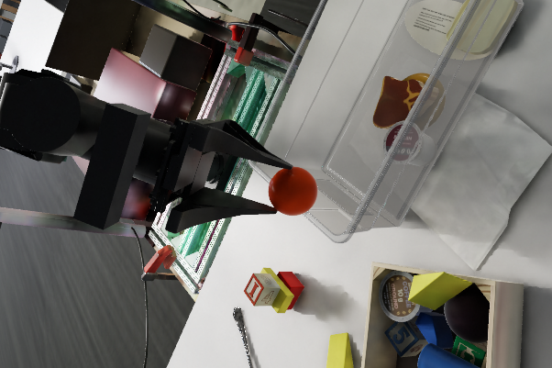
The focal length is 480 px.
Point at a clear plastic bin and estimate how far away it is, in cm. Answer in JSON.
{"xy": [336, 112], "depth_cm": 65.3}
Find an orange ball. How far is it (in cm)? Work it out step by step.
Pixel: (290, 193)
Endpoints: (268, 197), (317, 186)
Apparent size = √((317 - 268)² + (197 - 186)²) = 50 px
True size ≈ 4.9 cm
Depth = focal length · true size / apparent size = 480 · 4.9 / 50 = 47.0 cm
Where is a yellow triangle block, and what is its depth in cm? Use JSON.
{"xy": [437, 287], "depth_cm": 44.6}
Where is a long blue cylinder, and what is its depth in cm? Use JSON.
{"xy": [431, 359], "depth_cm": 44.2}
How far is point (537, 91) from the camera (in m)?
0.489
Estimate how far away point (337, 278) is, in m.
0.618
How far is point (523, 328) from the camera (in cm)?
44.9
